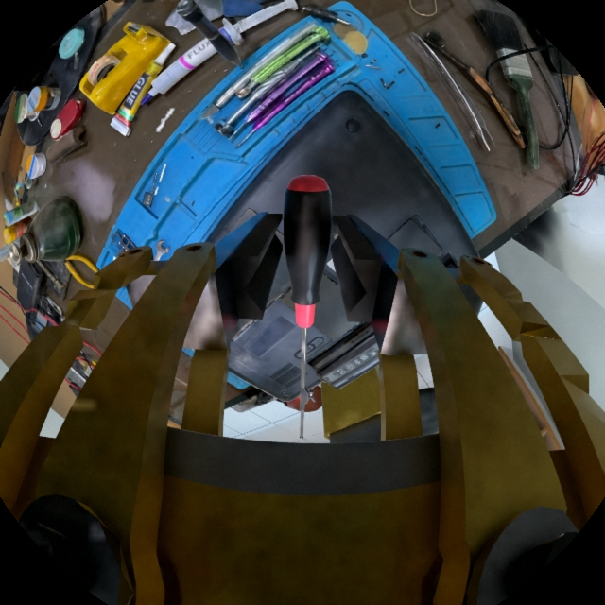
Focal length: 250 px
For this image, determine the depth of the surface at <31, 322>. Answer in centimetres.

It's about 28.6 cm away.

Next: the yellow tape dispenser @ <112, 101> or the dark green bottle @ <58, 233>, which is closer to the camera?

The yellow tape dispenser.

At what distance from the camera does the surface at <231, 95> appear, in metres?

Close to 0.164 m.

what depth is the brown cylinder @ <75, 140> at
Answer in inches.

Approximately 5.9 in.

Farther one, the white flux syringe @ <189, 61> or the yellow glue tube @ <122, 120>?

The yellow glue tube is the more distant one.

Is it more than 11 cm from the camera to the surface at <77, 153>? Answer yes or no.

yes

